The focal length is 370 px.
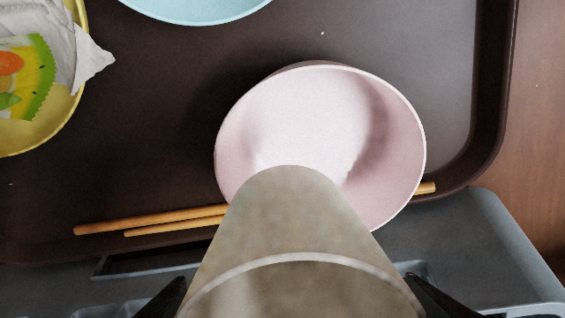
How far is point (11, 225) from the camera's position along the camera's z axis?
11.73 inches

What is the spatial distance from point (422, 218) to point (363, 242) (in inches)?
6.95

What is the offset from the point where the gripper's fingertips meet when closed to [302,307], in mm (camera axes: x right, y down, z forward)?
(4, 21, 37)

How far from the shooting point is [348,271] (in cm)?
16.2

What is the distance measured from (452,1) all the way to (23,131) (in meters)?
0.28

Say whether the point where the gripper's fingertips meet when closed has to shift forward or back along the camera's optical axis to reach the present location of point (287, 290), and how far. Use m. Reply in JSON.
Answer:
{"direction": "forward", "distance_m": 0.046}

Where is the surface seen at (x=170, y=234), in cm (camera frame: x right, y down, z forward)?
(-8.8, 5.9, 28.7)

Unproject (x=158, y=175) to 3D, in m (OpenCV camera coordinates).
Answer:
(-0.092, 0.012, 0.270)

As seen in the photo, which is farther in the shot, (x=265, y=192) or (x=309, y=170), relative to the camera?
(x=309, y=170)

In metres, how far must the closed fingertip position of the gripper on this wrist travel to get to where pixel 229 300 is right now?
0.04

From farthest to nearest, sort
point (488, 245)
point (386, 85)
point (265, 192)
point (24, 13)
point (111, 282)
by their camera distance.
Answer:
point (111, 282), point (488, 245), point (24, 13), point (386, 85), point (265, 192)

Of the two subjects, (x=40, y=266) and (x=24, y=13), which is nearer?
(x=24, y=13)

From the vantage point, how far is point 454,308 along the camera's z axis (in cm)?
9.6

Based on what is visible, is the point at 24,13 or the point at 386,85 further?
the point at 24,13

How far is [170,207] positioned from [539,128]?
0.27 meters

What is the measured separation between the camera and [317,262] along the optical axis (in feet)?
0.60

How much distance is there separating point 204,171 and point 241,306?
0.435 feet

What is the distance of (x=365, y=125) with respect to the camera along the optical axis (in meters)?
0.24

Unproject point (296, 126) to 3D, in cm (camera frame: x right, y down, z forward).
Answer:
(0.9, -2.2, 24.5)

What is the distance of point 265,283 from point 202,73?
13.3 cm

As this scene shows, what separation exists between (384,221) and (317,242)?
14.5 centimetres

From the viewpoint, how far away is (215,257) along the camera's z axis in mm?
103

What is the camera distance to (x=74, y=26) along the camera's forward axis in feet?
0.63

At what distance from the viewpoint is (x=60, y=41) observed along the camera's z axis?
20.8 cm

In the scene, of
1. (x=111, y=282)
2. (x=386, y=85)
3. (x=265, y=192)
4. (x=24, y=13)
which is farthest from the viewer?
(x=111, y=282)

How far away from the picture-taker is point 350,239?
102 millimetres

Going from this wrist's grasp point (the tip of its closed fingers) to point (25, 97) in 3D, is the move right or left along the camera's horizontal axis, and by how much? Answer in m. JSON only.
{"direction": "left", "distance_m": 0.151}
